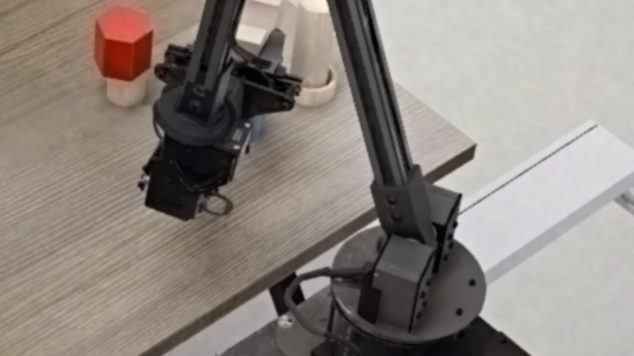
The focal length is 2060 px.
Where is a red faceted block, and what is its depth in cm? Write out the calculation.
Pixel: (111, 57)
Opposite edges: (121, 79), (125, 7)
Apparent size = √((125 − 121)² + (79 − 7)²) = 72 px
Actual size ≈ 5.4 cm
Distance = focal length × actual size / apparent size = 2060 × 5.4 / 72 = 154.5 cm
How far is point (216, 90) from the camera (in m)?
1.30
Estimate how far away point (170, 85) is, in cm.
133.4
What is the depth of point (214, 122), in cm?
132.0
